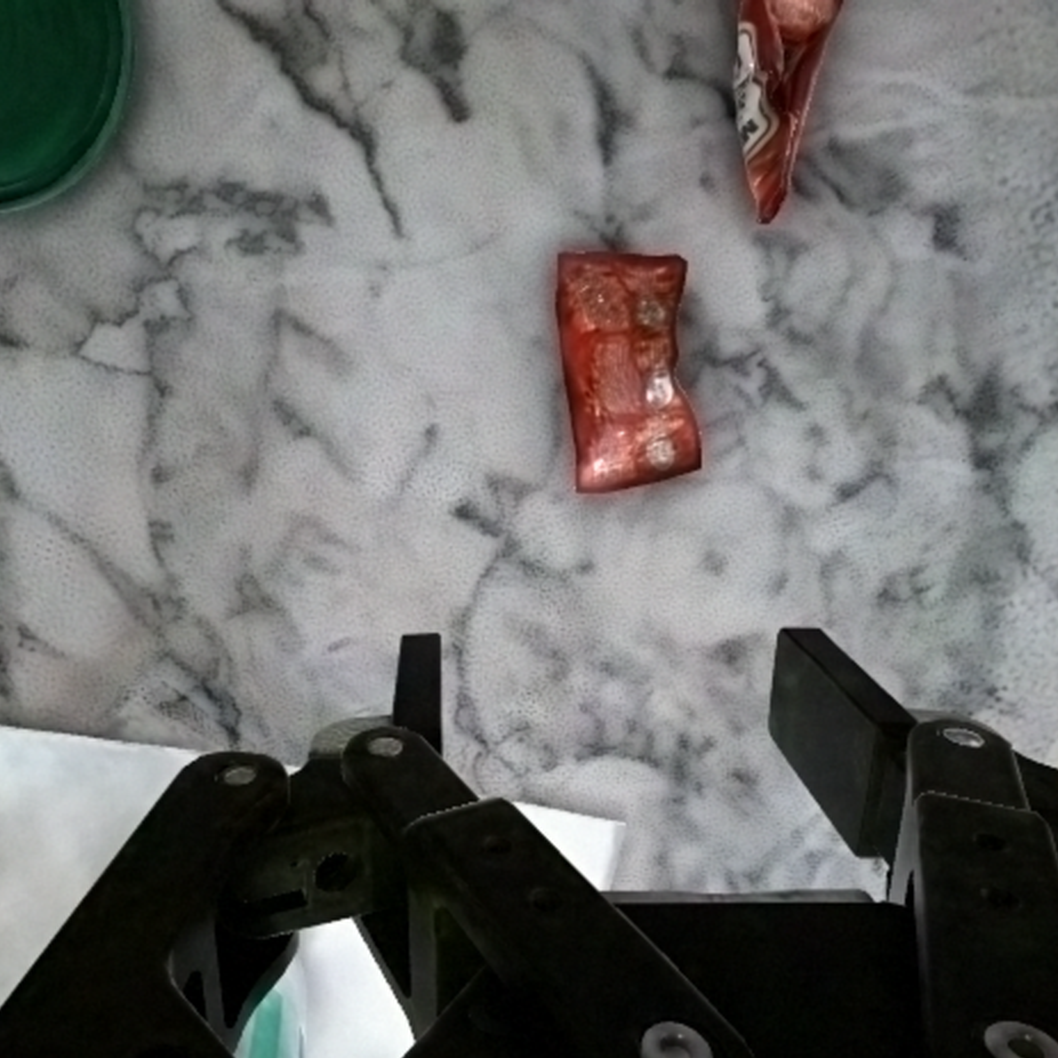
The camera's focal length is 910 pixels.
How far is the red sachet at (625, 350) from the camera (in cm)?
25.3
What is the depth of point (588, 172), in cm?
24.4
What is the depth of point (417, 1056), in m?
0.076
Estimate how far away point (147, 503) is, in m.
0.270
